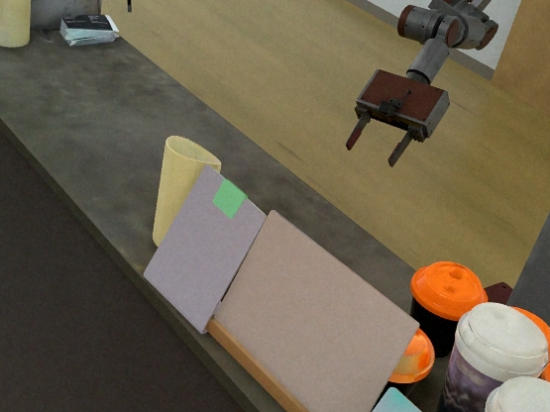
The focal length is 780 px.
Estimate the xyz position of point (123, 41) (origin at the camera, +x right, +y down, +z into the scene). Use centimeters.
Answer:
(-30.0, -32.7, 153.2)

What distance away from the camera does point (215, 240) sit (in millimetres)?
892

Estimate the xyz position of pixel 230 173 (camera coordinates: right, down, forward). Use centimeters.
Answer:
(-6.9, -4.9, 119.5)

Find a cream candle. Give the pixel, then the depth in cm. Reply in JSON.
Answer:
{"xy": [16, 10], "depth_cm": 137.4}

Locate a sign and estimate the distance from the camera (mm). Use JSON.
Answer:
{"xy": [294, 317], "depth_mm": 822}

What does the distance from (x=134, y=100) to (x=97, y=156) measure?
205 mm

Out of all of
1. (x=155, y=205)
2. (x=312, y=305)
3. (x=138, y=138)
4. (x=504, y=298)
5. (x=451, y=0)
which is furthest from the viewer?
(x=504, y=298)

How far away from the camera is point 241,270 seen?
86.9cm

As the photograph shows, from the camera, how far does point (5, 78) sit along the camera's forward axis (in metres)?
1.307

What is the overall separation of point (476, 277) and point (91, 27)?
0.915 metres

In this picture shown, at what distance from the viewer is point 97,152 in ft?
3.844

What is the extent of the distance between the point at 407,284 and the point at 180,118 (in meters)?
0.496

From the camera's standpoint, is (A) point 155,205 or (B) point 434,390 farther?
(A) point 155,205

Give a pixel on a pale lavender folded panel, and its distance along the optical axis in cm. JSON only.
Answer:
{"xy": [189, 277], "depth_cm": 90.6}

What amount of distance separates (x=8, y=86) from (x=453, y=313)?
82.5 centimetres

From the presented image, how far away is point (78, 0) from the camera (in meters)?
1.543

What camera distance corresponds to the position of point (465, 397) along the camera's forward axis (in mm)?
780

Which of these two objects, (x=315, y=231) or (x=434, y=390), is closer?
(x=434, y=390)

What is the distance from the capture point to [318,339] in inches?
31.59

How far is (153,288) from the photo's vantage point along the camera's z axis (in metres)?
0.940
